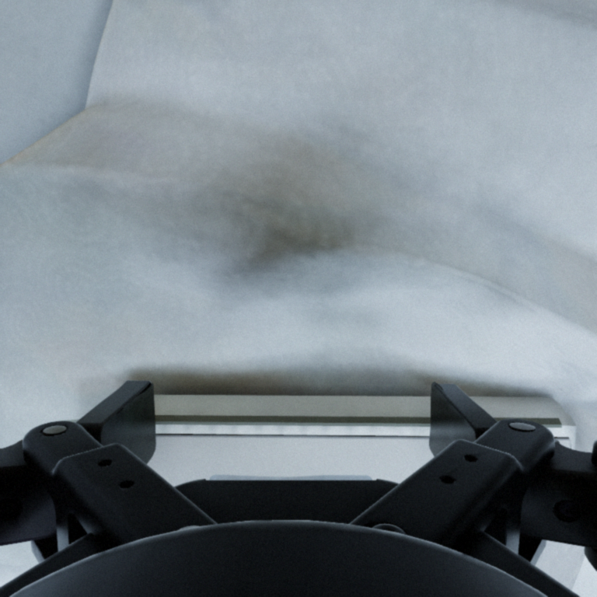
the camera and the spot at pixel x=430, y=251 more than 0.1 m apart? Yes or no?
Answer:
yes
Tell which is farther away: the spot at pixel x=80, y=401 or the spot at pixel x=355, y=503.
Answer:
the spot at pixel x=80, y=401
camera to the spot at pixel x=167, y=474 distance pls
Answer:
about 0.185 m
How far is the spot at pixel x=295, y=100 away from the spot at pixel x=309, y=123?
Answer:
about 0.010 m
